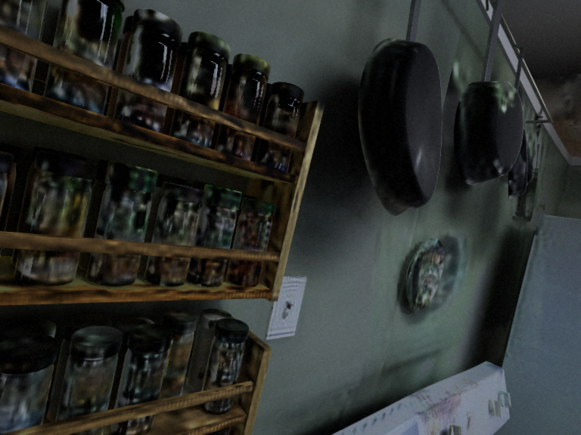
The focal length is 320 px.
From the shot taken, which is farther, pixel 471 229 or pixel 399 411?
pixel 471 229

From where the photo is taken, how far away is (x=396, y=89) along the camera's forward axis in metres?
0.397

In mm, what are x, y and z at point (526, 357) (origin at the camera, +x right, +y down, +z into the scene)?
(817, 485, 1091)

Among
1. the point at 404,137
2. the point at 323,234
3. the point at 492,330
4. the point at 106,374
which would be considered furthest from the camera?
the point at 492,330

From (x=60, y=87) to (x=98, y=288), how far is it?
0.158 meters

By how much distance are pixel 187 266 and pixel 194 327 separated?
0.102 m

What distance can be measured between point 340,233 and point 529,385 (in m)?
1.007

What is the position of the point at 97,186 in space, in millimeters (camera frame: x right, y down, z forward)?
(-182, -29, 298)

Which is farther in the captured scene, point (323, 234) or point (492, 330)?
point (492, 330)

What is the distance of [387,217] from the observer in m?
0.726

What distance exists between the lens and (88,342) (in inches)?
10.72

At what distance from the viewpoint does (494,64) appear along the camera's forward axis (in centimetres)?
98.8

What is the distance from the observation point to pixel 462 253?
3.546ft

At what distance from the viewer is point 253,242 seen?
35.8cm

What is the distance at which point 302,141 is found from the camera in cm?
37.4

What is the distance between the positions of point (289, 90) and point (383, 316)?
63.0 cm

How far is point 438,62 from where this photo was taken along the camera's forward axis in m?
0.759
